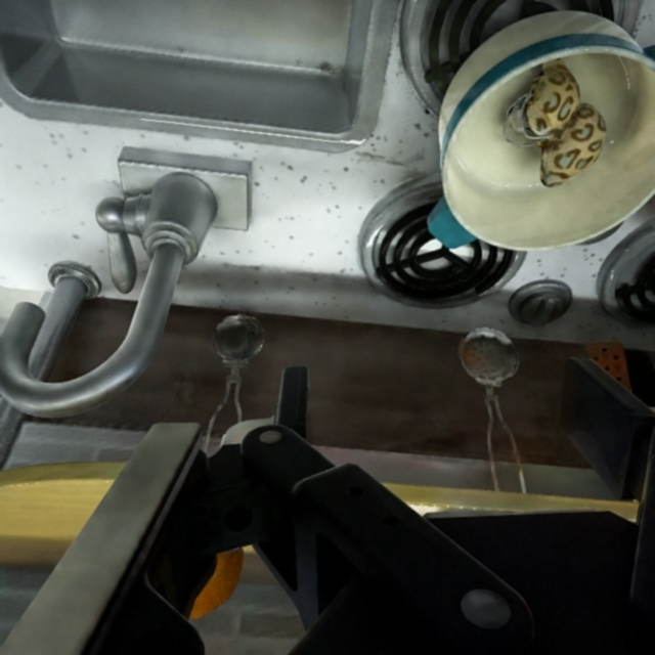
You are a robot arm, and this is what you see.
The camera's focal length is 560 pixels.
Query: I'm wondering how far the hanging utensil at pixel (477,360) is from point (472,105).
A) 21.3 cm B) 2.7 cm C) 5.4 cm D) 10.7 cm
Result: A
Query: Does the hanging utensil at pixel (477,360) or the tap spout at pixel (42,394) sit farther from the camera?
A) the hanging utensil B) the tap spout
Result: A
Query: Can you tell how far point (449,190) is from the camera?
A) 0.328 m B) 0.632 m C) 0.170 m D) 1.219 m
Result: A
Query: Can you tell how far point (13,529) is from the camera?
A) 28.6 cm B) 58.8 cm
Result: A
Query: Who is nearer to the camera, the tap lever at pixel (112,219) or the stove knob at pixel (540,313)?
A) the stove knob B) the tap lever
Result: B
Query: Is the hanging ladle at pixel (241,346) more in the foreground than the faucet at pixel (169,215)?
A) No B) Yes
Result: A
